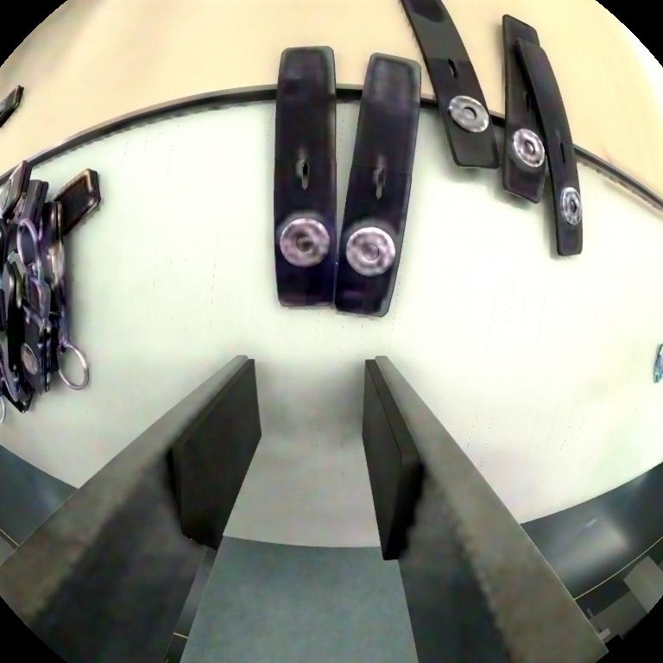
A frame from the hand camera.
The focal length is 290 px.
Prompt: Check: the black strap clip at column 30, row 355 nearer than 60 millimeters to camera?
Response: No

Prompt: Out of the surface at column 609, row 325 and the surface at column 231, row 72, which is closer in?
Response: surface at column 231, row 72

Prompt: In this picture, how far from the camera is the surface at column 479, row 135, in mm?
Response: 73

